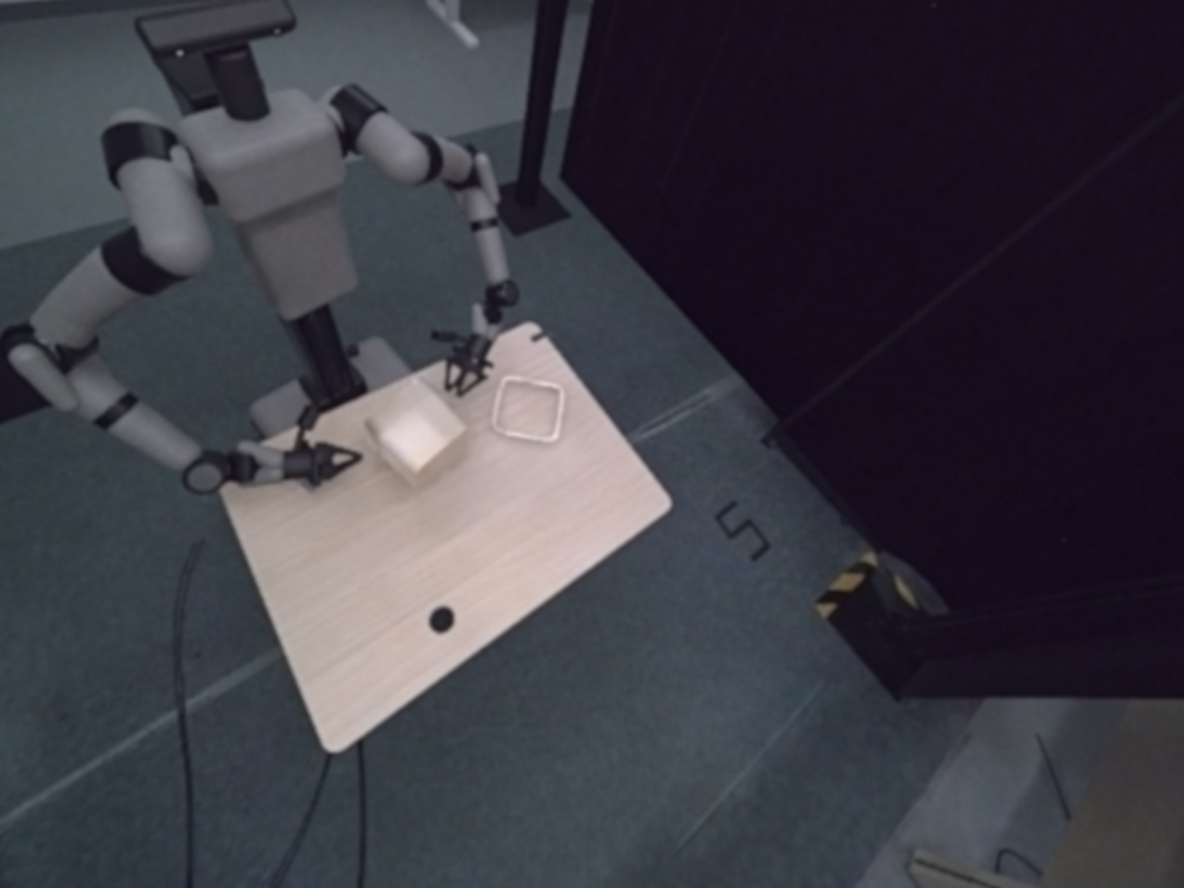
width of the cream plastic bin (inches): 6.2
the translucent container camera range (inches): 40.4
